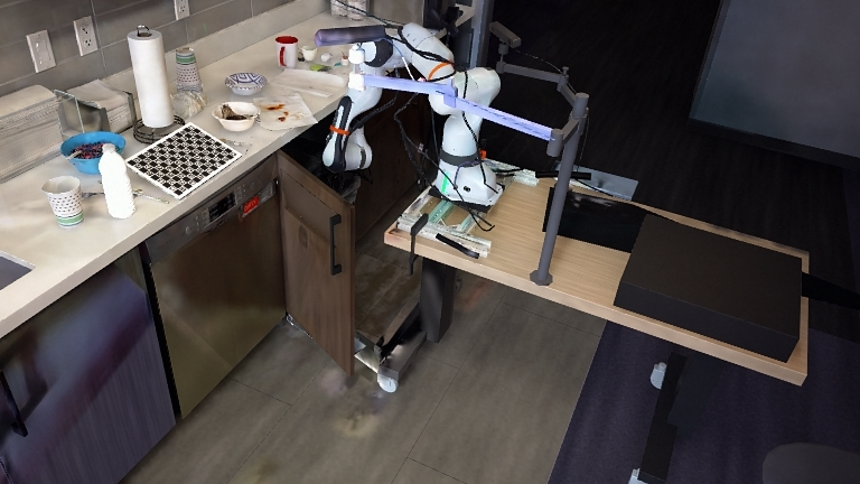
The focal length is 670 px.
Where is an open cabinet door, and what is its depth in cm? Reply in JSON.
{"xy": [311, 304], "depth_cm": 245.9}
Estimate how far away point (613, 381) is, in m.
2.65
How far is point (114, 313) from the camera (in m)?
1.79
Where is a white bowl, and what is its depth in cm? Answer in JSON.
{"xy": [240, 106], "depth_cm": 231.2}
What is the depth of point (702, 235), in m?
2.01
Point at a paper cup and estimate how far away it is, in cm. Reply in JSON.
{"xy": [69, 193], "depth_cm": 168.9}
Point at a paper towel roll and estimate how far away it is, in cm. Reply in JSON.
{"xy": [148, 81], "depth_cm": 205.3}
